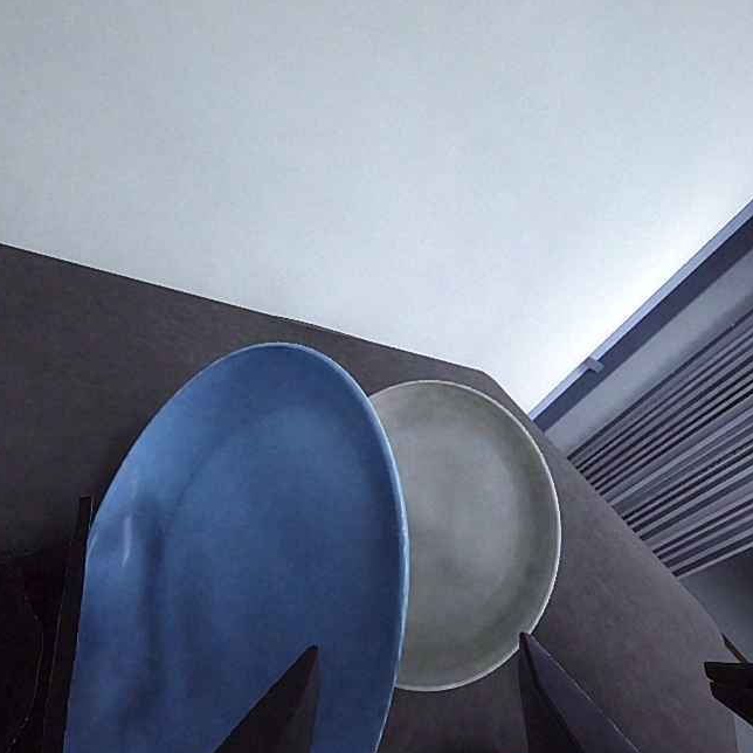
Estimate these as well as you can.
(1) Relative to the hand, does point [510, 653] fall on the left or right?
Solution: Right, that's it.
(2) What is the separation between the fingertips and point [368, 526]? Roughly is fine.
Solution: 6cm, roughly.
(3) How far do I need to slide sideways to line up with point [25, 614]? Roughly is fine.
Solution: For point [25, 614]: 18cm to the left.
